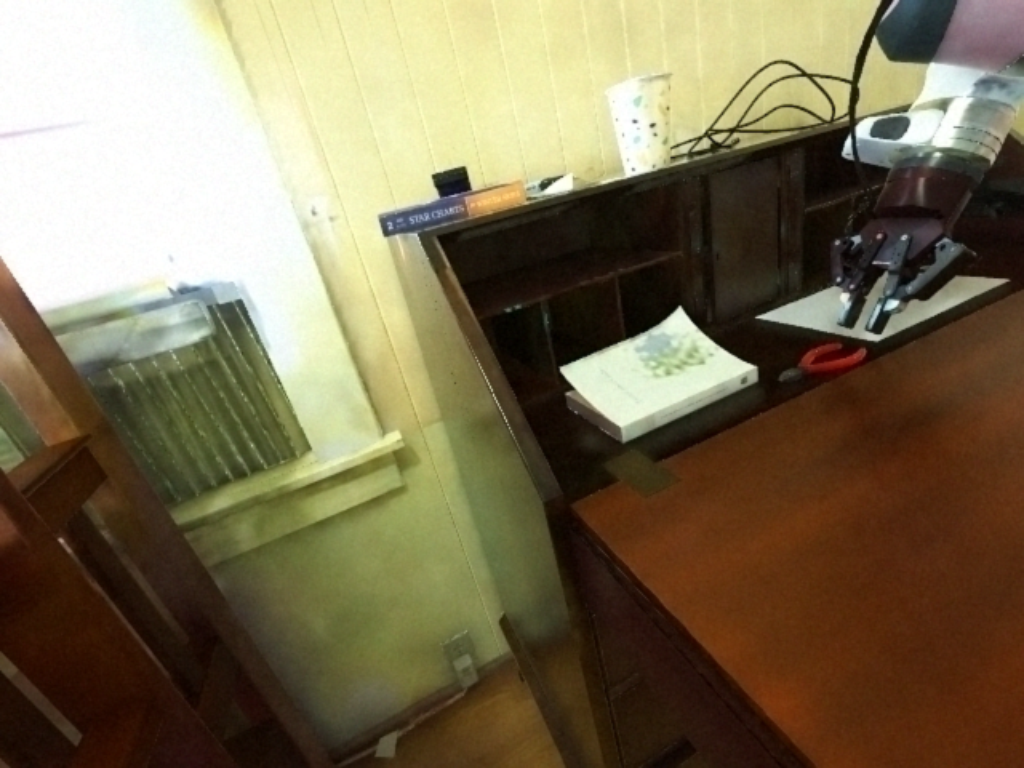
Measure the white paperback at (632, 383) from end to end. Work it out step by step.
True span ≈ 20.4 cm
Edges: (574, 411), (716, 345)
Span in pixels = √((716 − 574)² + (411 − 345)²) = 157 px
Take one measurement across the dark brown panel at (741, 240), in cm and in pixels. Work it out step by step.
True span ≈ 22.4 cm
Edges: (741, 165), (741, 313)
Span in pixels = 313 − 165 = 148 px
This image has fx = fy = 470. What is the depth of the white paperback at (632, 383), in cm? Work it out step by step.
Depth = focal length × true span / span in pixels = 470 × 20.4 / 157 = 61.1 cm
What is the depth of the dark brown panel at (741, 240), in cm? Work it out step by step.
Depth = focal length × true span / span in pixels = 470 × 22.4 / 148 = 71.1 cm
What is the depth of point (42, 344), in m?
0.591
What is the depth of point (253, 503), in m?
0.801
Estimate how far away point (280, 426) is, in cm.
87.8
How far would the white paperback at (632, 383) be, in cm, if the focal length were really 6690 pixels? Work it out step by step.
Depth = focal length × true span / span in pixels = 6690 × 20.4 / 157 = 869.3 cm
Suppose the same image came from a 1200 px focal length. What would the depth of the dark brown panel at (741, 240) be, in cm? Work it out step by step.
Depth = focal length × true span / span in pixels = 1200 × 22.4 / 148 = 181.6 cm
